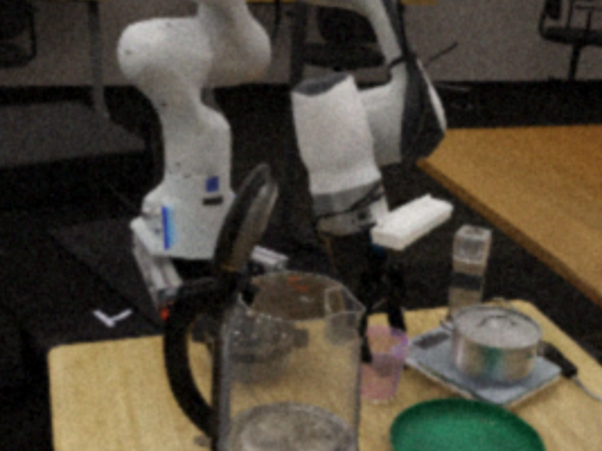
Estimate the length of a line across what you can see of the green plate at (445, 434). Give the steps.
Real span: about 18.4 cm
Edge pixels: (390, 448), (545, 448)
Span in pixels = 545 - 390 = 155 px
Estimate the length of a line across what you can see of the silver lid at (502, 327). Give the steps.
Real span: about 12.3 cm
Edge pixels: (451, 319), (543, 334)
Span in pixels = sqrt((543 - 451)^2 + (334 - 319)^2) = 93 px
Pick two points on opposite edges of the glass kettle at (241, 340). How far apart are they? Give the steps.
Real span: about 21.6 cm
Edge pixels: (162, 337), (360, 345)
Span in pixels = sqrt((360 - 162)^2 + (345 - 337)^2) = 198 px
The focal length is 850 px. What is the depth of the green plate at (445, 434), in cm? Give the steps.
Depth = focal length * real span / span in pixels = 850 * 18.4 / 155 = 100.9 cm
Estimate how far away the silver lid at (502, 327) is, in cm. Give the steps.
Depth = focal length * real span / span in pixels = 850 * 12.3 / 93 = 112.4 cm
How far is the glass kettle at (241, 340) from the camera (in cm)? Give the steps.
Depth = focal length * real span / span in pixels = 850 * 21.6 / 198 = 92.7 cm
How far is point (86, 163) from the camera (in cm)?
185.2
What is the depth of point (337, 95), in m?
0.978
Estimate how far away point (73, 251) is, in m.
1.602
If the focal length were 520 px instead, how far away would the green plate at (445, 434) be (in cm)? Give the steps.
Depth = focal length * real span / span in pixels = 520 * 18.4 / 155 = 61.7 cm
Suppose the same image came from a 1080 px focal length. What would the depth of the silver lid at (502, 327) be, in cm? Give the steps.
Depth = focal length * real span / span in pixels = 1080 * 12.3 / 93 = 142.8 cm
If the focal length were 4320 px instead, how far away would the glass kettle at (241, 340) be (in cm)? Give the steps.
Depth = focal length * real span / span in pixels = 4320 * 21.6 / 198 = 471.3 cm
